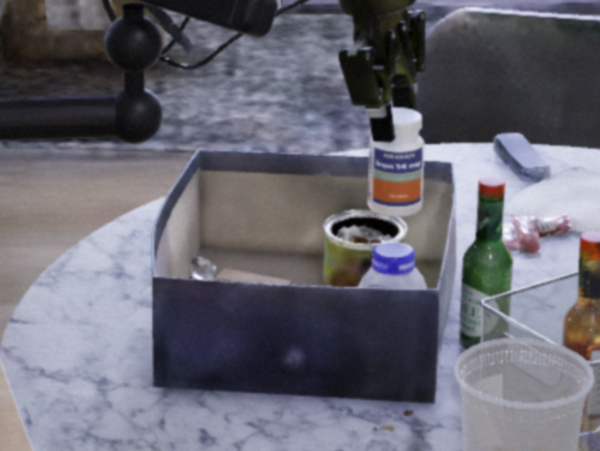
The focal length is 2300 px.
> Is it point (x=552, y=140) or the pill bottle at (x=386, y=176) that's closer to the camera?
The pill bottle at (x=386, y=176).
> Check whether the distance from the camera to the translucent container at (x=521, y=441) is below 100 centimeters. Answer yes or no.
No.
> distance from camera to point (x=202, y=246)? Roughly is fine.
245 centimeters.
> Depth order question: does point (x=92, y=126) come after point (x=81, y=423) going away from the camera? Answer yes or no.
No.
